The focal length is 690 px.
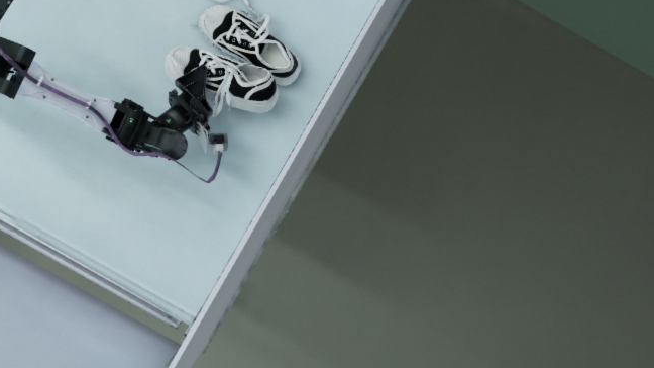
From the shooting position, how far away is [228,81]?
143.4 centimetres

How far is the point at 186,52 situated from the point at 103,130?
0.279m

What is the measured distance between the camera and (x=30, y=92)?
1197 millimetres

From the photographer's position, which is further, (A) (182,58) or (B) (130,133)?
(A) (182,58)

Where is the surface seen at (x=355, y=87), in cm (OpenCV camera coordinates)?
(6.5, -22.2, 159.4)

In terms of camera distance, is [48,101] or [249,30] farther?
[249,30]

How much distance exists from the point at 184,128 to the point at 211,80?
4.79 inches

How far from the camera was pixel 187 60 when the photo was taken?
1467 mm

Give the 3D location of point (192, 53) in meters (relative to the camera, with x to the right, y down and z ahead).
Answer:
(-0.289, -0.279, 1.473)

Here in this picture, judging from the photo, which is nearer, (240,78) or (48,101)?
(48,101)

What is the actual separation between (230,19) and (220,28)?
31 mm

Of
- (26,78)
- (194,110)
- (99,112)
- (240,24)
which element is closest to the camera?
(26,78)

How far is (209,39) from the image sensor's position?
5.041ft

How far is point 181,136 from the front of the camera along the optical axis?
1.335 m

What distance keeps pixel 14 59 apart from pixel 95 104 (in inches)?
6.38

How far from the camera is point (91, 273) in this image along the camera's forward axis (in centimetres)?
152.2

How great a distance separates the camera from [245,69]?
1482 mm

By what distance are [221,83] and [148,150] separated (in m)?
0.209

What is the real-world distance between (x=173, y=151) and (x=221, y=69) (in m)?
0.223

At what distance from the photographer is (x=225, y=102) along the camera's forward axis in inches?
58.23

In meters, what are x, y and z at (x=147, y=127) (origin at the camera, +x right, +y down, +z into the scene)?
(-0.349, -0.109, 1.340)

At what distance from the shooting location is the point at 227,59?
1.456 m

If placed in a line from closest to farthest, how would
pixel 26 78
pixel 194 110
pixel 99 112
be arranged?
pixel 26 78 < pixel 99 112 < pixel 194 110
